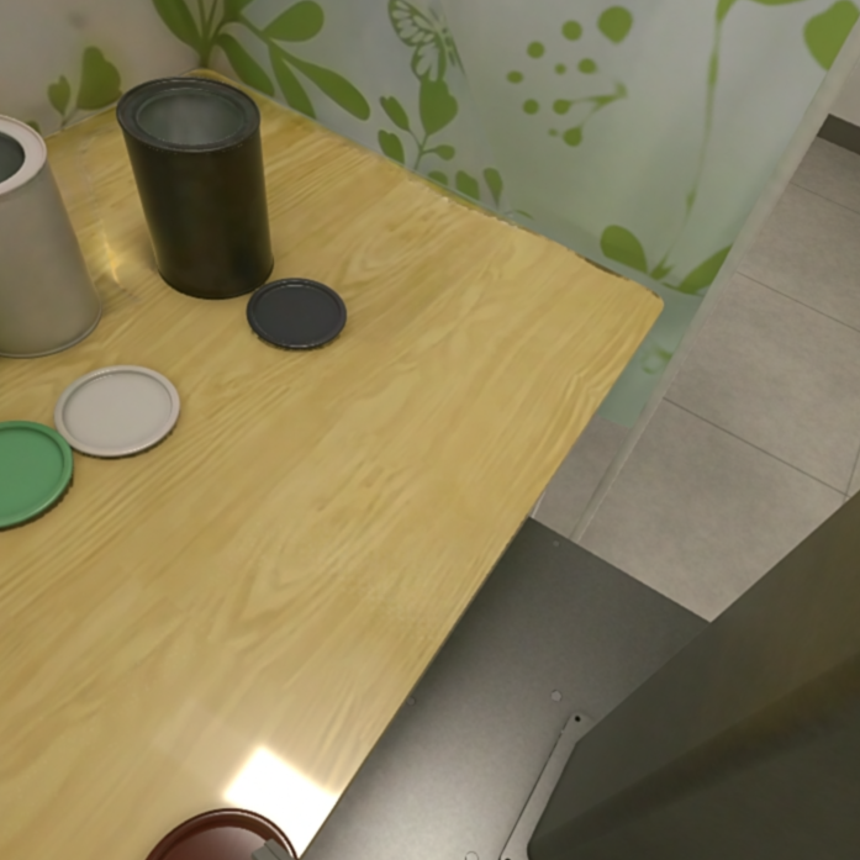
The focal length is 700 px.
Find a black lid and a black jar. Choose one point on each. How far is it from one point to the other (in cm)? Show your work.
Black lid: at (312, 311), depth ≈ 62.0 cm
Black jar: at (181, 151), depth ≈ 49.9 cm
Difference in the image plane ≈ 10.9 cm
Depth difference = 62.0 − 49.9 = 12.1 cm
Straight-line distance = √(difference in the image plane² + depth difference²) = √(10.9² + 12.1²) = 16.3 cm
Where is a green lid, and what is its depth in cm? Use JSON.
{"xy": [1, 454], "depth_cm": 49.1}
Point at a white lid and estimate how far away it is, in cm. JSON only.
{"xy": [111, 400], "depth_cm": 53.3}
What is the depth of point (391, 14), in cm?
62.2
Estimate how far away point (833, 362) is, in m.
1.849
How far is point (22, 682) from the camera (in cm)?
41.5
